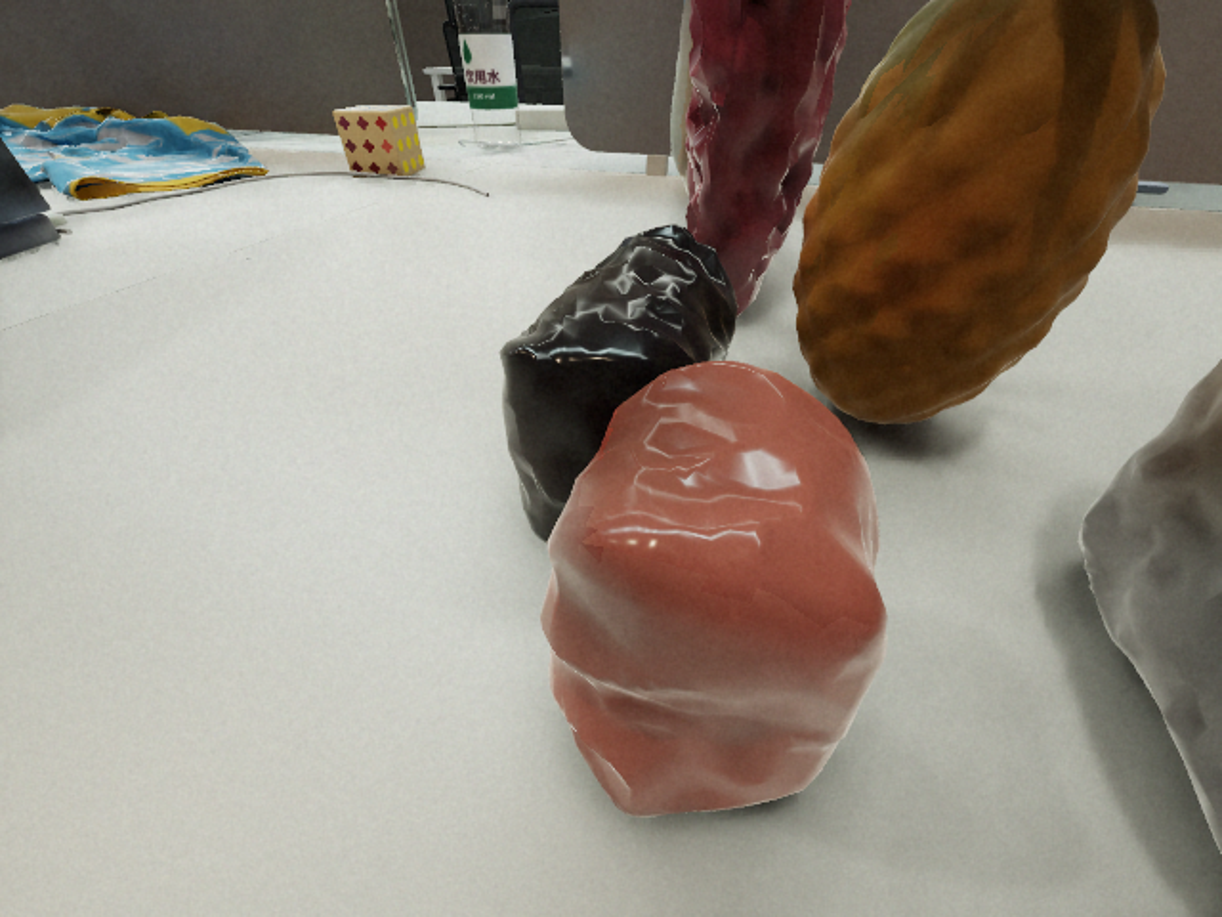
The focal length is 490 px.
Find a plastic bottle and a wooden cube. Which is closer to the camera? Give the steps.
Plastic bottle: pixel (474, 16), depth ~ 55.6 cm
Wooden cube: pixel (375, 144), depth ~ 49.0 cm
Depths: 49.0 < 55.6
Closer: wooden cube
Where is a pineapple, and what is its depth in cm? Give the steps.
Position in the image: (896, 249)
Edge pixels: (842, 118), (1099, 263)
Span in pixels = sqrt((1099 - 842)**2 + (263 - 118)**2) = 295 px
Actual span ~ 7.1 cm
Distance from the camera = focal length * actual span / span in pixels = 490 * 7.1 / 295 = 11.8 cm
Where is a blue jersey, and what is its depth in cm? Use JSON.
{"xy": [119, 146], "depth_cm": 61.1}
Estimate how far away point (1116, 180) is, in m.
0.107
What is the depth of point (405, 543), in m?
0.136
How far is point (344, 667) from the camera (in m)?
0.109
